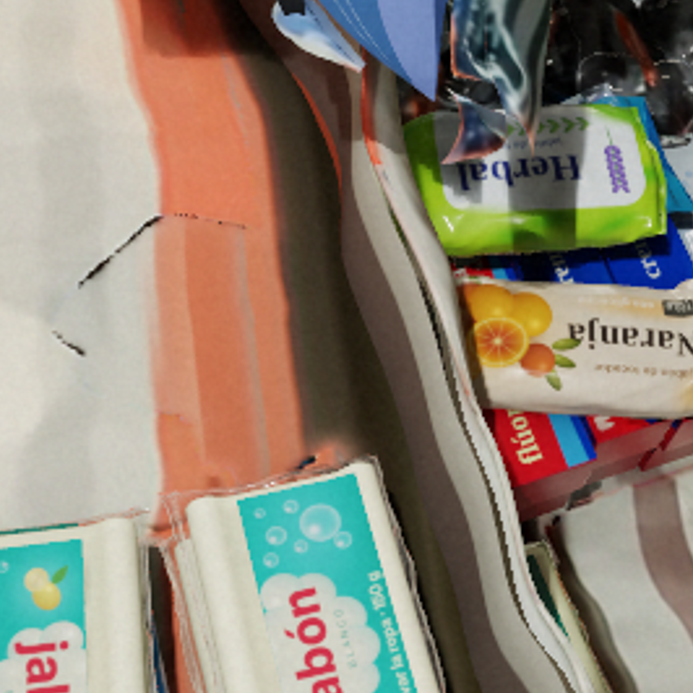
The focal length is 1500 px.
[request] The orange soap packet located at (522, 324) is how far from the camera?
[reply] around 56.7 cm
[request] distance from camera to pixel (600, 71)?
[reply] around 65.7 cm
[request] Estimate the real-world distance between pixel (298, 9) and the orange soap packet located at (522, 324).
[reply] around 19.6 cm
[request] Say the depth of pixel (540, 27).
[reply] around 39.0 cm
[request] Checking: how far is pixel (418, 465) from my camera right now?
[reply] around 50.4 cm
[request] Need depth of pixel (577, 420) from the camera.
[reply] around 57.9 cm
